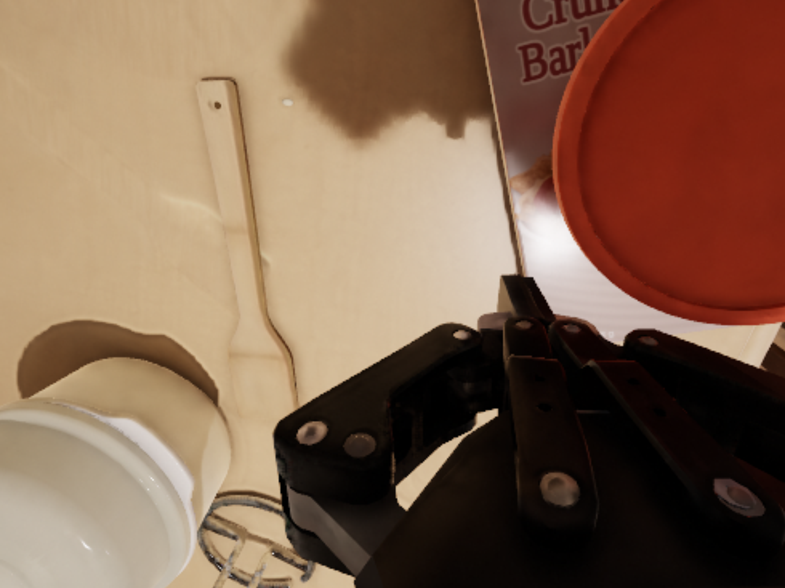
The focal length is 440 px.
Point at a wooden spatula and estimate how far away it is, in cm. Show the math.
Location: (266, 353)
Endpoints: (206, 81), (272, 421)
Size in the image = sqrt((272 - 206)^2 + (421 - 81)^2) = 346 px
Actual size: about 29.7 cm
Distance = focal length * actual size / size in the image = 440 * 29.7 / 346 = 37.8 cm
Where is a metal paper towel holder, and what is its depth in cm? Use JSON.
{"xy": [263, 585], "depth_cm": 48.8}
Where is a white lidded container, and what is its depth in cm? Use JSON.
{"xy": [197, 459], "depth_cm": 37.8}
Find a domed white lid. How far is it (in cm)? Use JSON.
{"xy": [96, 518], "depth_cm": 30.3}
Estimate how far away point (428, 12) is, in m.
0.290
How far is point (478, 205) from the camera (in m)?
0.325
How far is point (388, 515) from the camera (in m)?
0.077
